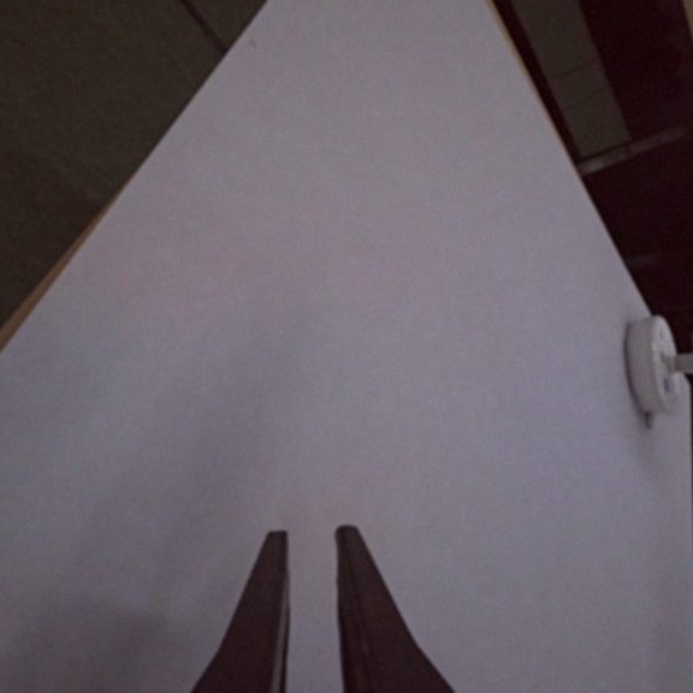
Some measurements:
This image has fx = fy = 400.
[request] Is the gripper lined up with the surface at (272, 141) to within 40 mm?
A. No
B. Yes
[reply] A.
[request] Is the gripper lined up with the surface at (124, 367) to within 30 mm?
A. No
B. Yes
[reply] A.
[request] Could you tell me the side and height adjustment to line the gripper up with the surface at (505, 73)?
A. right: 174 mm, down: 142 mm
B. left: 174 mm, up: 142 mm
C. left: 174 mm, down: 142 mm
D. right: 174 mm, up: 142 mm
[reply] D.
[request] What's the forward offset of the surface at (124, 367) from the fingertips along the tool axis?
A. 44 mm
B. 74 mm
[reply] A.
[request] In the approach direction, what's the distance between the fingertips and the surface at (505, 73)?
A. 157 mm
B. 336 mm
[reply] B.
[request] Forward distance along the approach axis, fingertips to the surface at (272, 141)?
A. 129 mm
B. 65 mm
[reply] A.
